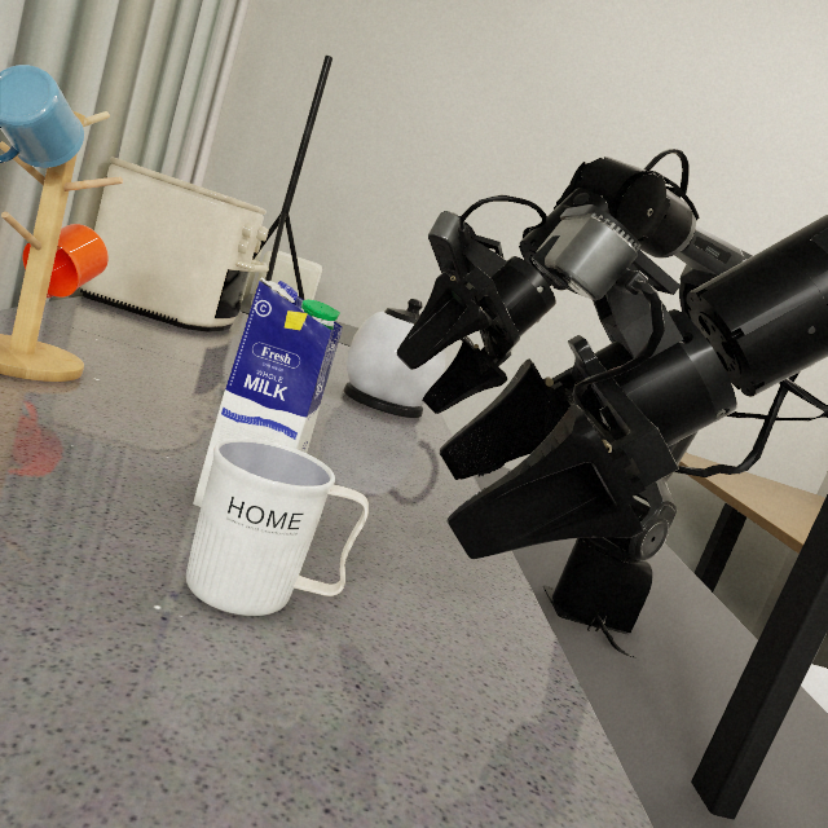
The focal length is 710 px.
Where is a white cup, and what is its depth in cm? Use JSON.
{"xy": [264, 527], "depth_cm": 44.5}
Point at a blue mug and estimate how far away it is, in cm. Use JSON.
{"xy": [47, 115], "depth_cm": 68.1}
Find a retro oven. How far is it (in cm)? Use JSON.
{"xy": [163, 230], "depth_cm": 127.8}
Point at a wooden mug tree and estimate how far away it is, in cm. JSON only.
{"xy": [29, 351], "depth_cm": 81.3}
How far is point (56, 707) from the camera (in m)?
0.338
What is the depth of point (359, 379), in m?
1.203
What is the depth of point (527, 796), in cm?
38.7
